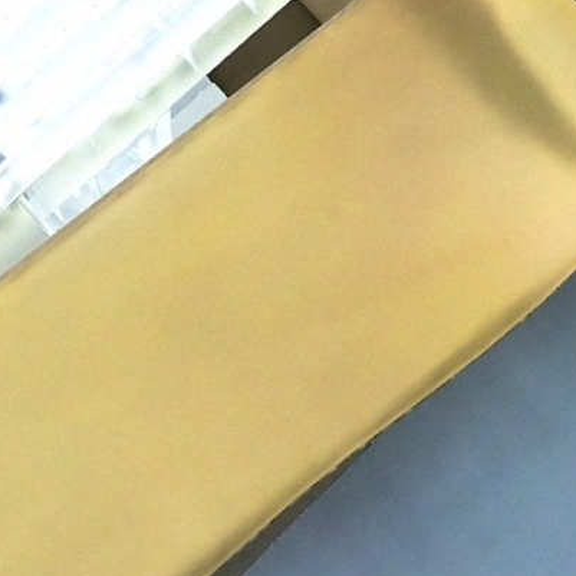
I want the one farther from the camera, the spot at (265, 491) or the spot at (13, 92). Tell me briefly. The spot at (13, 92) is further away.
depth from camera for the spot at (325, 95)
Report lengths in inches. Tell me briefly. It's 34.2 inches away.
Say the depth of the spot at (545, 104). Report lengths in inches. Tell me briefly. Roughly 32.8 inches from the viewpoint.
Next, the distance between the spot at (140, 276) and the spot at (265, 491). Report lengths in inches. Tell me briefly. Looks like 4.9 inches.
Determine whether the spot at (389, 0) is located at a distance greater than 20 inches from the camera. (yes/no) yes
